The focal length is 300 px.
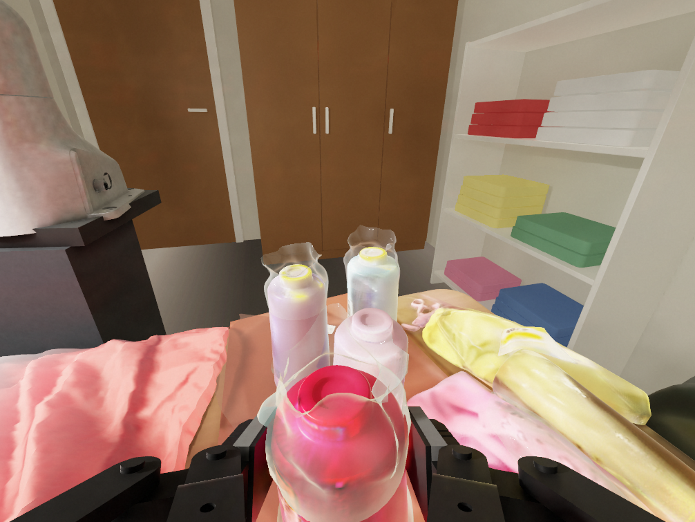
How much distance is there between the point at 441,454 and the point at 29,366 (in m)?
0.360

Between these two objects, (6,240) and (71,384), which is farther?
(6,240)

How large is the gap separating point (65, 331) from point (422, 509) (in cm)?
48.5

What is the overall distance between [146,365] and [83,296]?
165mm

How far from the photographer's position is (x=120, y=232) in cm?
44.2

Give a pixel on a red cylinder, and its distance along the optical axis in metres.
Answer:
[327,473], 0.085 metres

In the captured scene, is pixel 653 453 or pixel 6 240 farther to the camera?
pixel 6 240

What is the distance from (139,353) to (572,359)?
0.387 meters

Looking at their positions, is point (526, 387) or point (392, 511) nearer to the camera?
point (392, 511)

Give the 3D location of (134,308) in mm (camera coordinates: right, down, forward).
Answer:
(-332, 75, 470)

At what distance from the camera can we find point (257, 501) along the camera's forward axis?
89mm

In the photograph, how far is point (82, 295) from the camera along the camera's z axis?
36.8 cm

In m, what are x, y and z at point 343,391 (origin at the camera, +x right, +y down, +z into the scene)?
(-0.001, 0.047, 0.108)

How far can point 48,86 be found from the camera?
0.349 metres

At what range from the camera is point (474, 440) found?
0.219m

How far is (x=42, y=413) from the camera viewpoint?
22.0 cm

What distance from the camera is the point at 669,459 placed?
0.180 metres

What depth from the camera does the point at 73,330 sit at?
38.7 cm
